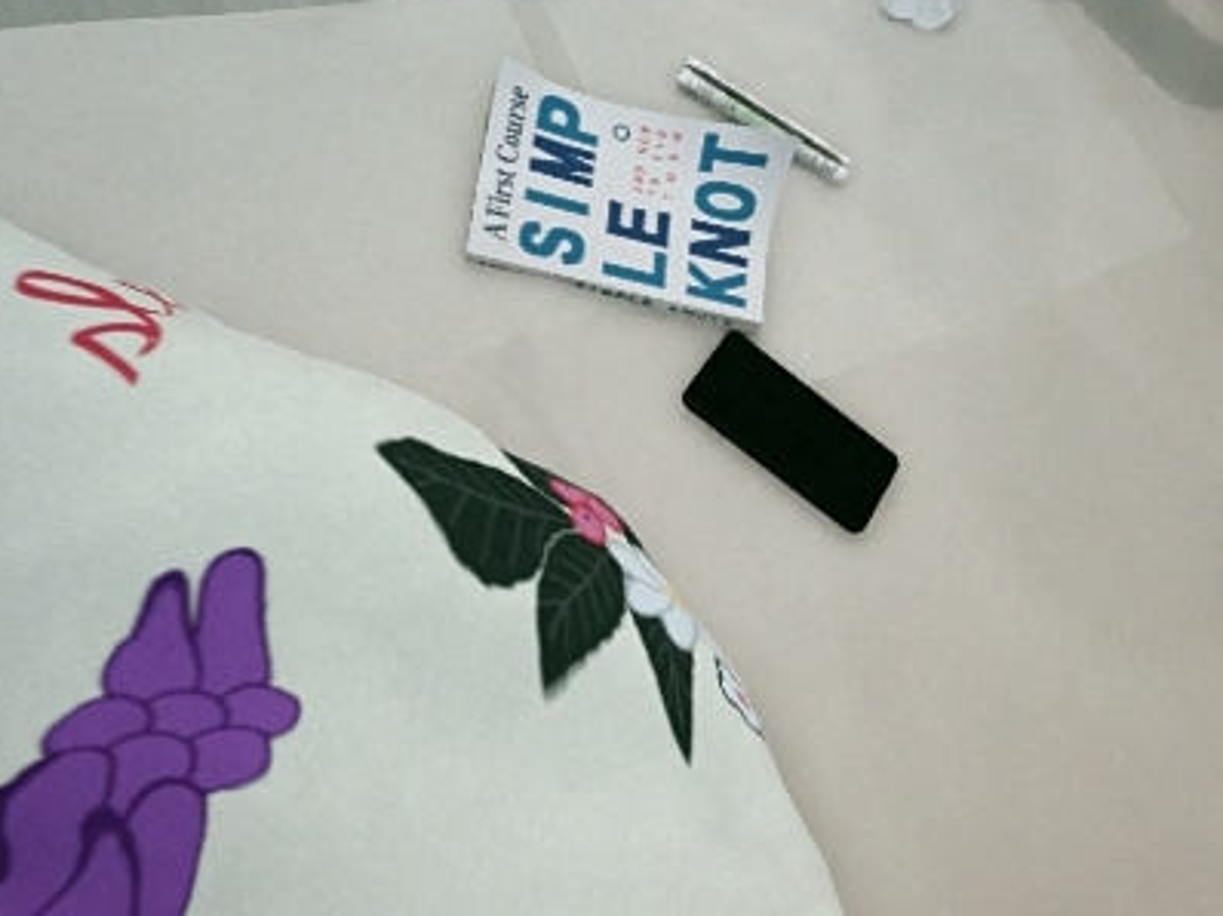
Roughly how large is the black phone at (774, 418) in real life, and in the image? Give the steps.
True size ≈ 15.2 cm
Opposite edges: (703, 363), (881, 500)
Apparent size = √((881 - 703)² + (500 - 363)²) = 225 px
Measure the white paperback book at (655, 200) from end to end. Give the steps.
True size ≈ 20.4 cm
Opposite edges: (479, 157), (770, 229)
Apparent size = √((770 - 479)² + (229 - 157)²) = 300 px
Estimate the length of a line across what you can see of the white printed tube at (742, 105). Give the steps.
True size ≈ 14.7 cm
Opposite edges: (685, 69), (848, 174)
Apparent size = √((848 - 685)² + (174 - 69)²) = 194 px
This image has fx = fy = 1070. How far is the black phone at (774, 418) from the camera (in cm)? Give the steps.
Depth = focal length × true size / apparent size = 1070 × 15.2 / 225 = 72.3 cm
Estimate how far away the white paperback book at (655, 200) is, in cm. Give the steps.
Depth = focal length × true size / apparent size = 1070 × 20.4 / 300 = 72.8 cm
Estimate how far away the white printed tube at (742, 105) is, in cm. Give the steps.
Depth = focal length × true size / apparent size = 1070 × 14.7 / 194 = 81.1 cm
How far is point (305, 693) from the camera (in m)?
0.465
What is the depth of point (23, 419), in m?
0.442
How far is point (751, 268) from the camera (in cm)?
75.1
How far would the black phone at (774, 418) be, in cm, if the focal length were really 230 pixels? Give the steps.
Depth = focal length × true size / apparent size = 230 × 15.2 / 225 = 15.5 cm
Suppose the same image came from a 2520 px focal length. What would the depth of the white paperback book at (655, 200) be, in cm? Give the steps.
Depth = focal length × true size / apparent size = 2520 × 20.4 / 300 = 171.4 cm
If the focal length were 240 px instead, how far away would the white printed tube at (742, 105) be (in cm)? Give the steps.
Depth = focal length × true size / apparent size = 240 × 14.7 / 194 = 18.2 cm
